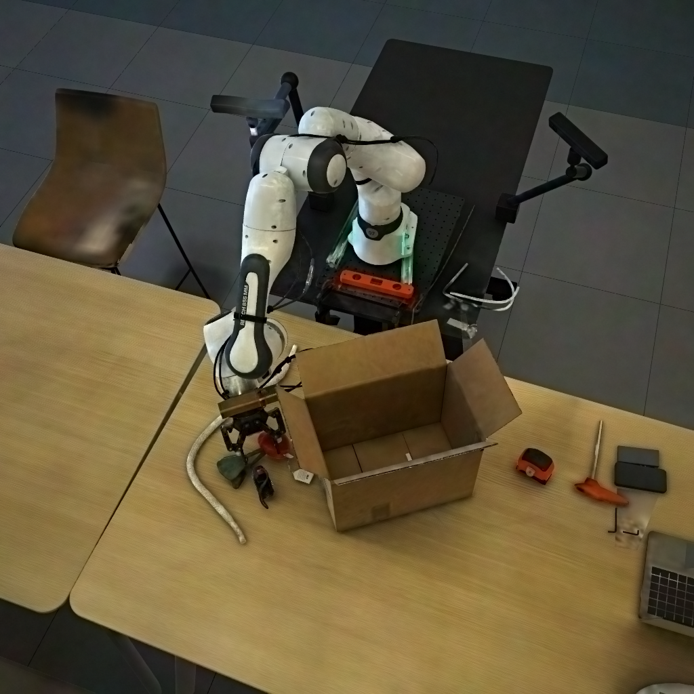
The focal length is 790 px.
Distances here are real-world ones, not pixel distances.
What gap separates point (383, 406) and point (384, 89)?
4.299ft

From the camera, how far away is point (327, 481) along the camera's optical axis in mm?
1680

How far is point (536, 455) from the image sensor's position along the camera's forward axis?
1821 mm

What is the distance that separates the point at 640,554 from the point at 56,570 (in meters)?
1.304

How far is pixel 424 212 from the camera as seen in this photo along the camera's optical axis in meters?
2.322

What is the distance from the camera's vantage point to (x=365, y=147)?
5.822ft

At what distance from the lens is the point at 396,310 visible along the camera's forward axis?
2136 millimetres

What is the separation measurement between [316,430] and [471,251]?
75.4 centimetres

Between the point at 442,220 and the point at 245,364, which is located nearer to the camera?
the point at 245,364

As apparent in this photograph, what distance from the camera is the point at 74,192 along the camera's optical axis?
281.2 cm

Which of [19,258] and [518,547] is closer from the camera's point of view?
[518,547]

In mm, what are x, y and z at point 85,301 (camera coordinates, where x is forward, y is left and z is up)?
(2215, 730, 126)

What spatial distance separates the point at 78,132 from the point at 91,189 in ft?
0.672

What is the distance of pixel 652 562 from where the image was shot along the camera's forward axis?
1740 mm

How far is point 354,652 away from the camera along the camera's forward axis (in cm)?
166.1

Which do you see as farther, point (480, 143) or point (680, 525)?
point (480, 143)

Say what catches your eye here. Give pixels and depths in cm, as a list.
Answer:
- cardboard box [358, 401]: 177.9 cm
- phone [648, 478]: 185.3 cm
- chair [118, 158]: 282.8 cm
- spirit level [388, 289]: 212.5 cm

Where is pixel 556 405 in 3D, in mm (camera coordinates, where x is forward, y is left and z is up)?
(1986, -524, -147)
